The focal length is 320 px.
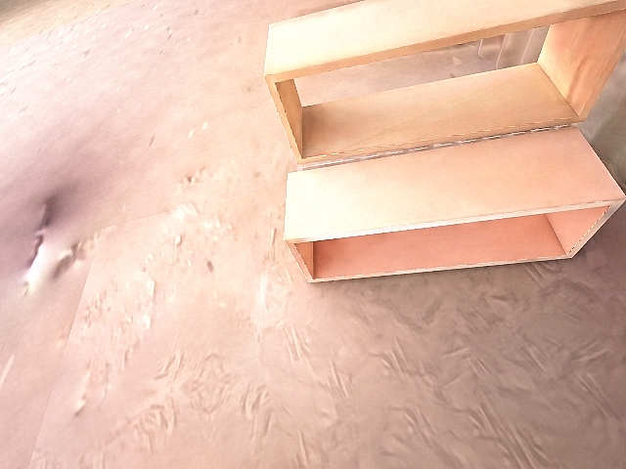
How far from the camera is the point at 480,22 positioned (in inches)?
13.18

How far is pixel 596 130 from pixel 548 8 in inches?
12.42

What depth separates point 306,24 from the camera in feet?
1.391

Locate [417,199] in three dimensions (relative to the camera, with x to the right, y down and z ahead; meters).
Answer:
(0.135, -0.045, 0.410)

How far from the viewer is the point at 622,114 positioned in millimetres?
482

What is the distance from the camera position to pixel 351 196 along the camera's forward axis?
0.438m

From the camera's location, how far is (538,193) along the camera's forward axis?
0.375m

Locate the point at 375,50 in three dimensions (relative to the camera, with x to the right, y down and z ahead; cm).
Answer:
(6.9, -20.5, 35.3)

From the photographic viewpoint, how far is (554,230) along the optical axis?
47.9 centimetres

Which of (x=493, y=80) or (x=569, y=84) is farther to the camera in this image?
(x=493, y=80)

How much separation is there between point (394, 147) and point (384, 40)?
14.5cm

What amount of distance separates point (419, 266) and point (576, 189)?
0.709ft

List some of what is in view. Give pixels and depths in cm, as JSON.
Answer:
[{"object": "open wooden box", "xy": [381, 115], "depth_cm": 50.1}]

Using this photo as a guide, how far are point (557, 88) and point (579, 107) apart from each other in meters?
0.057

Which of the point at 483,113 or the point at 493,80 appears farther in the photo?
the point at 493,80

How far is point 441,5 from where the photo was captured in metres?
0.372

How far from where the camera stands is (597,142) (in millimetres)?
532

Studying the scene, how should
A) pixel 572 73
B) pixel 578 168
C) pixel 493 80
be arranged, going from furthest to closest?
pixel 493 80 > pixel 572 73 > pixel 578 168
